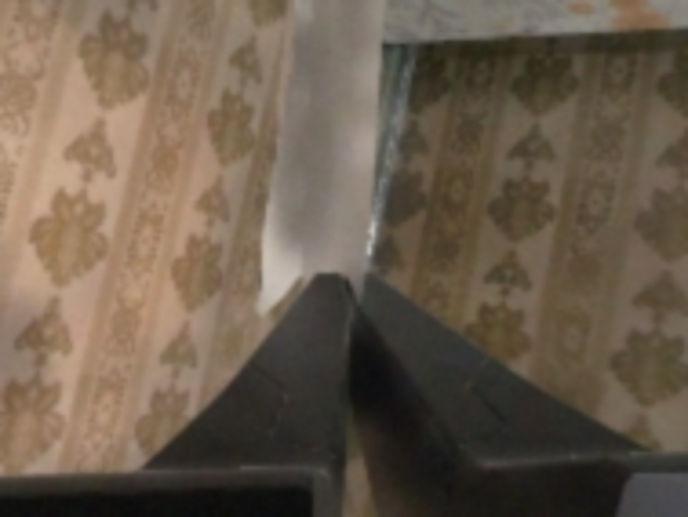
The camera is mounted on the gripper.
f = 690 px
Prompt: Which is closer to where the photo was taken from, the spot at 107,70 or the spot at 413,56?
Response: The closer one is the spot at 107,70.

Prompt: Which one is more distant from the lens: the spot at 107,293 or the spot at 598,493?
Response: That's the spot at 107,293.

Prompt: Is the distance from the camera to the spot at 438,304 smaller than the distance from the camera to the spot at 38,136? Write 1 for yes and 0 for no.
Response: 0

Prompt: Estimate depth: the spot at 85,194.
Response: The depth is 49.0cm.

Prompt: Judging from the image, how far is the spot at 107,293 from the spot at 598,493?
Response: About 52.1cm, straight-line.

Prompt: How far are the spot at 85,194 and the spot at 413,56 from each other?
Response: Roughly 46.5cm in a straight line.

